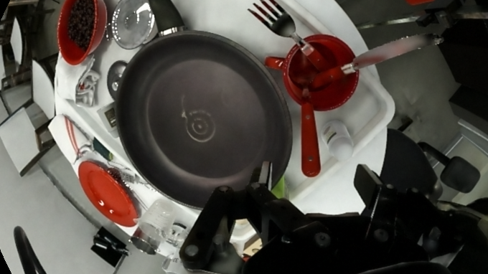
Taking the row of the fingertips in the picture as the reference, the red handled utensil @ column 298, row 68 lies above it.
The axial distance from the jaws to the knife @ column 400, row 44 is 0.9 inches.
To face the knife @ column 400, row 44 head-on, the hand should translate 3.4 inches to the right and 4.6 inches up.
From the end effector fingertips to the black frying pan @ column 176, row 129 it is 10.8 inches.
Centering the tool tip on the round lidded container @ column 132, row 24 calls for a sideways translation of 10.3 inches to the left.
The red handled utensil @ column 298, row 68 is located 6.4 inches from the end effector's fingertips.
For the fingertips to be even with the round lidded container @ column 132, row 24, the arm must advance 4.2 inches.
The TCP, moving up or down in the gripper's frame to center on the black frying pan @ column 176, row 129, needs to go 0.5 inches down.
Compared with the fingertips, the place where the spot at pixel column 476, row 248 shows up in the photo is lower.
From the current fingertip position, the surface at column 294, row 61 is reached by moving 0.4 inches to the left, 3.9 inches up and 5.5 inches forward.
